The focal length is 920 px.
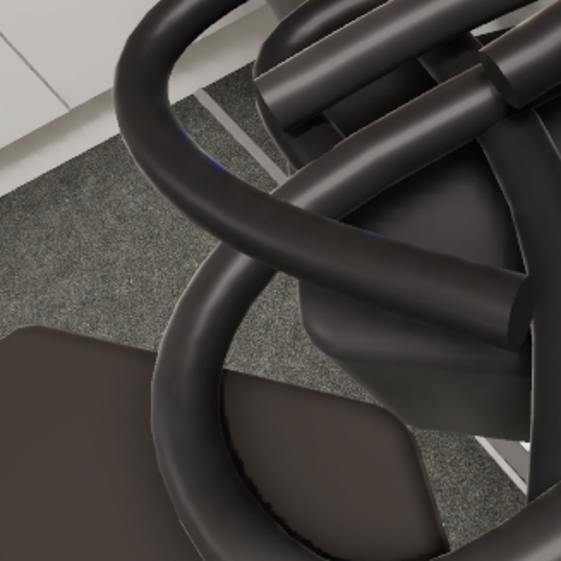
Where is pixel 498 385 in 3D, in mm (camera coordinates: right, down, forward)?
(26, 12, 113)

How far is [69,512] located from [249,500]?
0.91 inches

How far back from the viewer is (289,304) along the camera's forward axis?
1005 mm

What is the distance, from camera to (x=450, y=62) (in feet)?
0.35

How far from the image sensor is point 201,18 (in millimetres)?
117

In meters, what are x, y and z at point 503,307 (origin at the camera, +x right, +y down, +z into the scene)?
(0.019, 0.002, 0.081)

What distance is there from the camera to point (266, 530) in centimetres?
8.7

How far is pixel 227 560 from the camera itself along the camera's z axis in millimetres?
86

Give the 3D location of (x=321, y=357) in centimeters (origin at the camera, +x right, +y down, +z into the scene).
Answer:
(4.2, 7.6, 96.3)

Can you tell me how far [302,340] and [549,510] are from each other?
2.962 ft

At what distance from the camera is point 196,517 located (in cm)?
8.9

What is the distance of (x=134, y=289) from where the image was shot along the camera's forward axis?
109.2cm

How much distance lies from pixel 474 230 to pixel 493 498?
2.527ft

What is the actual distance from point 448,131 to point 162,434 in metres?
0.04

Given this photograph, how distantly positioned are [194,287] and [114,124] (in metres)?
1.14

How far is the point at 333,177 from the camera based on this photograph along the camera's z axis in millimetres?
100

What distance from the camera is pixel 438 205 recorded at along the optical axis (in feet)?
0.39
